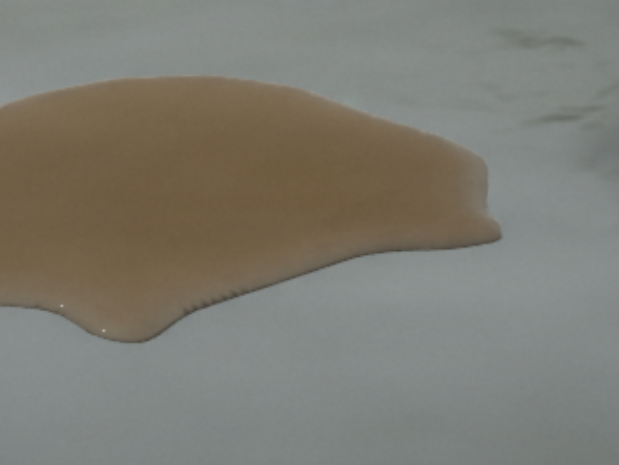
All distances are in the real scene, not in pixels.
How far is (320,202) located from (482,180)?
0.02 m

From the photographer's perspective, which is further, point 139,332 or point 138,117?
point 138,117

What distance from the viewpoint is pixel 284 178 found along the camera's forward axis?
1.108 feet

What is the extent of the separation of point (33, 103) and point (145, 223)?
4.2cm

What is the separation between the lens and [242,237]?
32.2 cm

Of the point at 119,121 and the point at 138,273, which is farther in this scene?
the point at 119,121

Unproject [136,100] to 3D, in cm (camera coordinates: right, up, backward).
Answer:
(-2.1, 1.6, -36.3)

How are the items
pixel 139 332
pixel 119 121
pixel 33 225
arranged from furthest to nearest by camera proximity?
pixel 119 121, pixel 33 225, pixel 139 332

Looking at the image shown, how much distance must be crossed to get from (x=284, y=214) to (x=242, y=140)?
0.02 metres

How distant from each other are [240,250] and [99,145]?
37 mm

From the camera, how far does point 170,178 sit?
33.9cm

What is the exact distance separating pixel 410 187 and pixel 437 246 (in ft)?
0.05

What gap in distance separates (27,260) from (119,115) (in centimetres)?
4.4

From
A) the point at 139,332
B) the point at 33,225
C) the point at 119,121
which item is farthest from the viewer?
the point at 119,121

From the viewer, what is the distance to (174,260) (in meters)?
0.32

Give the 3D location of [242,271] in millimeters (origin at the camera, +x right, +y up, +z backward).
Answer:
(-7, -4, -314)

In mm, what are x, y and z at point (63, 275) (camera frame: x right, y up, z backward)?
(-25, -4, -315)

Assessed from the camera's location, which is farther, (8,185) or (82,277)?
(8,185)

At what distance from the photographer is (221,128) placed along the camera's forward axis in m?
0.35

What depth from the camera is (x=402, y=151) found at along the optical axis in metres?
0.34

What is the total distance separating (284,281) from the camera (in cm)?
31.4

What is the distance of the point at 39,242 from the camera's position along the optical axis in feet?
1.06

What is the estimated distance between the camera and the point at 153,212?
1.082ft
